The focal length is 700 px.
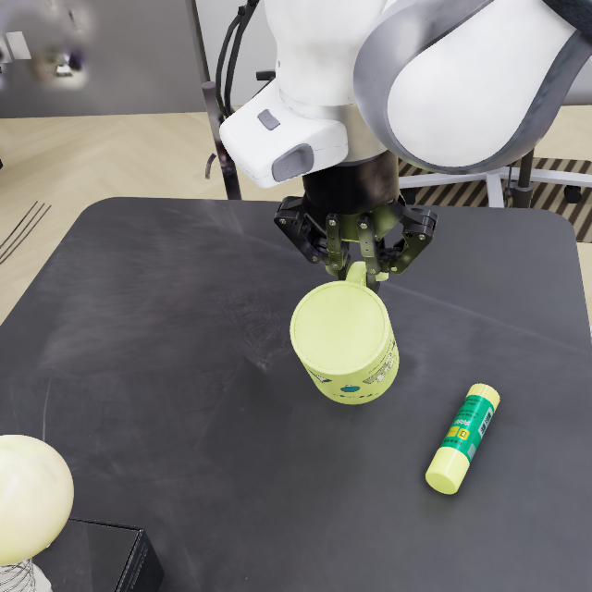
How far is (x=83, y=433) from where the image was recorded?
719 millimetres

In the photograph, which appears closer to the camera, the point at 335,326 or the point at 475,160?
the point at 475,160

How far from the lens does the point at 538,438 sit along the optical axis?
0.660 meters

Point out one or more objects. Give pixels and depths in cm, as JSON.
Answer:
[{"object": "mug", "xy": [359, 339], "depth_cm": 57.4}, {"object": "black box", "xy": [138, 569], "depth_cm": 53.9}]

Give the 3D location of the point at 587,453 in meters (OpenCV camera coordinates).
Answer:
(0.269, 0.146, 0.643)

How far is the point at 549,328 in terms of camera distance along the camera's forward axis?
2.507 feet

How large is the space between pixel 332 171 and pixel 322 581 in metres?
0.335

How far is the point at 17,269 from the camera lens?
7.149 feet

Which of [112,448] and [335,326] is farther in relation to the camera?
[112,448]

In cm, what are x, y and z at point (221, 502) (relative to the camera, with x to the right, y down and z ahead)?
(-6.9, 19.1, 64.2)

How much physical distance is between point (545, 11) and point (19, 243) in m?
2.226

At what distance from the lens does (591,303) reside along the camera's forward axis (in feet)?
5.967

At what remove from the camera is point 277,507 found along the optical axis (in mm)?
633

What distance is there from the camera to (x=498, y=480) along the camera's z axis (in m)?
0.631

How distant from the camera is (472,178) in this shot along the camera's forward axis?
212.6 cm

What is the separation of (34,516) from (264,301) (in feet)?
1.617

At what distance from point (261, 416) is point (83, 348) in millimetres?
244

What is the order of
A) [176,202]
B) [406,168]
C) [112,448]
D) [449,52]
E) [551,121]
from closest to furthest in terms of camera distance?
[449,52], [551,121], [112,448], [176,202], [406,168]
